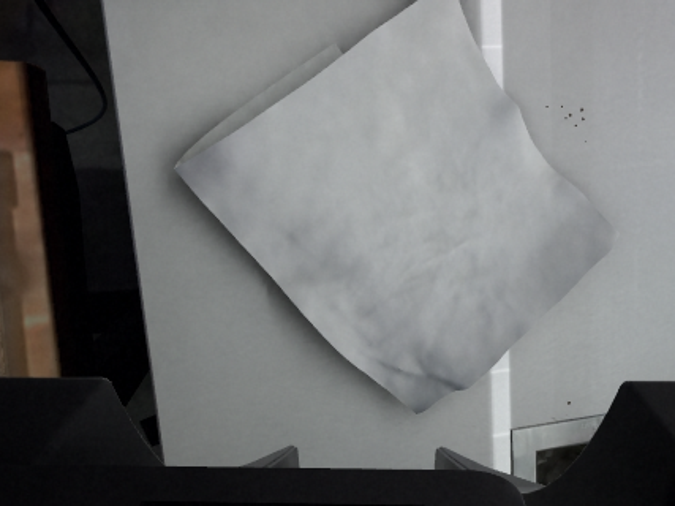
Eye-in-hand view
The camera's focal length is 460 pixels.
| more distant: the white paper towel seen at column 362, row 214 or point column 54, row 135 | Point column 54, row 135 |
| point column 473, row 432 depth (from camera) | 28.1 cm |
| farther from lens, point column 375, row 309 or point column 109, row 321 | Point column 109, row 321 |
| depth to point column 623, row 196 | 27.8 cm |
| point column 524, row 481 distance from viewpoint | 9.3 cm |
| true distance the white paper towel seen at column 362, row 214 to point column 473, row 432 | 15.3 cm |
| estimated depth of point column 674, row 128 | 27.8 cm |
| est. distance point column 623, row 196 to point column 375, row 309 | 17.2 cm |
